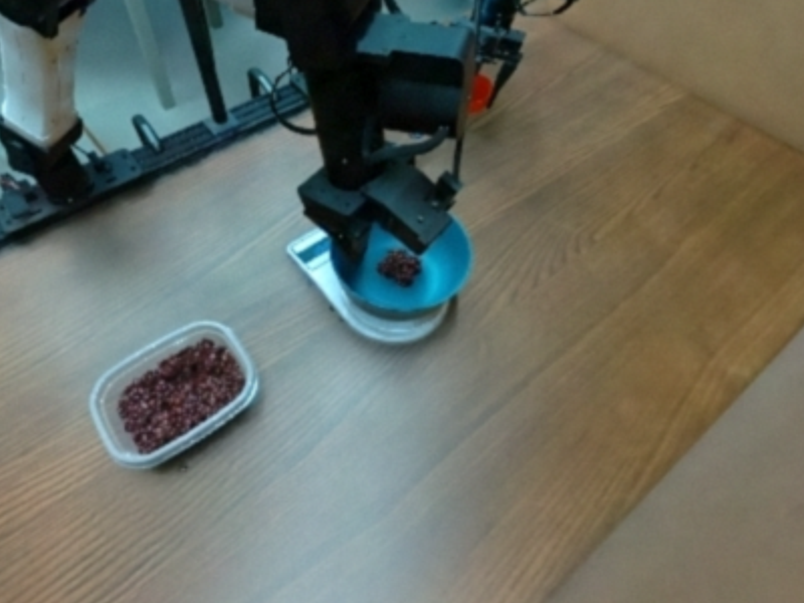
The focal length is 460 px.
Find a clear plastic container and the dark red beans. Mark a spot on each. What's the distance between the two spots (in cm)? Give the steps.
Clear plastic container: at (135, 364), depth ≈ 50.5 cm
Dark red beans: at (173, 370), depth ≈ 51.9 cm
Difference in the image plane ≈ 3.7 cm
Depth difference = 51.9 - 50.5 = 1.4 cm
Total distance = √(difference in the image plane² + depth difference²) = √(3.7² + 1.4²) = 4.0 cm
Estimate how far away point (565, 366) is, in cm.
58.8
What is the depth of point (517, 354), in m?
0.594
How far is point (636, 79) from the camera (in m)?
0.888
